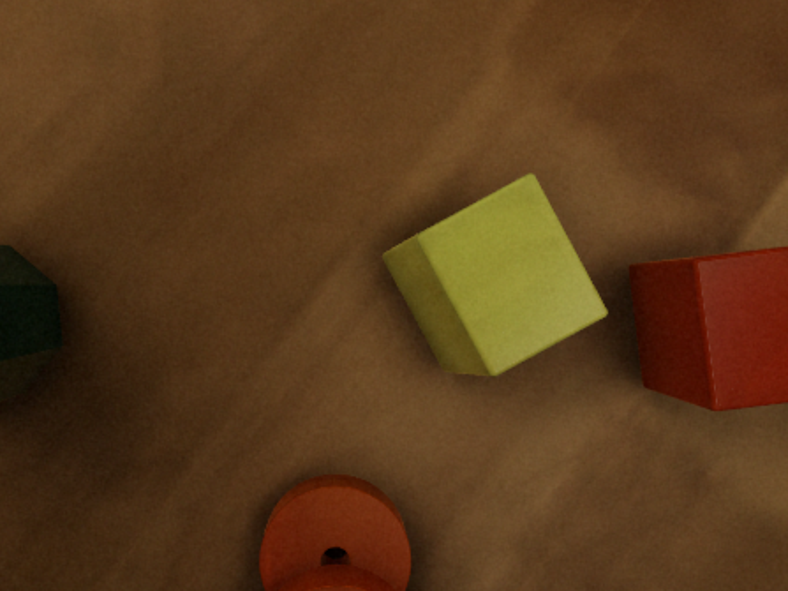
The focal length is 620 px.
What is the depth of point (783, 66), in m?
0.16
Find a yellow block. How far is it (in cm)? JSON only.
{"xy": [499, 307], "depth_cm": 12.9}
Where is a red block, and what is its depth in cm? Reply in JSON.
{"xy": [762, 334], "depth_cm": 12.9}
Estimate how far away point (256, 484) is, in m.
0.16
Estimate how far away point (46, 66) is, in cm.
15.5
